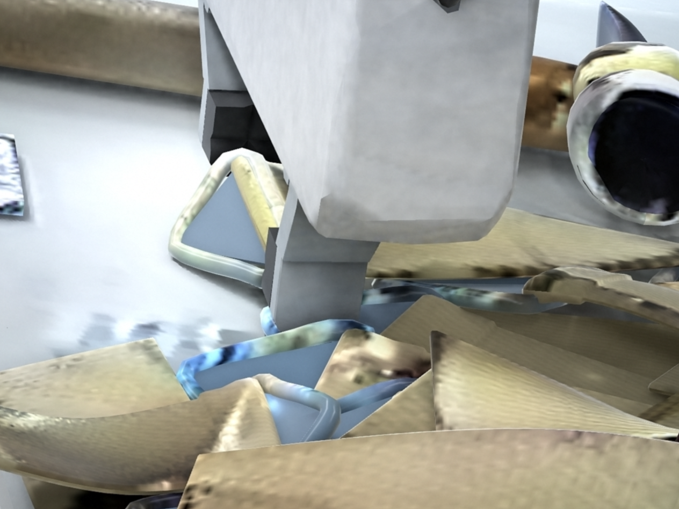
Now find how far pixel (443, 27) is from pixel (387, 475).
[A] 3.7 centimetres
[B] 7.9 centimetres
B
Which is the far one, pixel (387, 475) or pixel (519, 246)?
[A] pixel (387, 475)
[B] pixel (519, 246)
B
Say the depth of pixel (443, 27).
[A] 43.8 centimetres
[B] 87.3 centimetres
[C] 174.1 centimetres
A
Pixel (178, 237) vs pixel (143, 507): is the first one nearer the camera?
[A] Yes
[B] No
B
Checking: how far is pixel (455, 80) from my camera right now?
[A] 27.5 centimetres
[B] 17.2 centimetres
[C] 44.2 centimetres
C
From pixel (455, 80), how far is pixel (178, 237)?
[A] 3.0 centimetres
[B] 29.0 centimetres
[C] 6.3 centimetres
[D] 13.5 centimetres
D
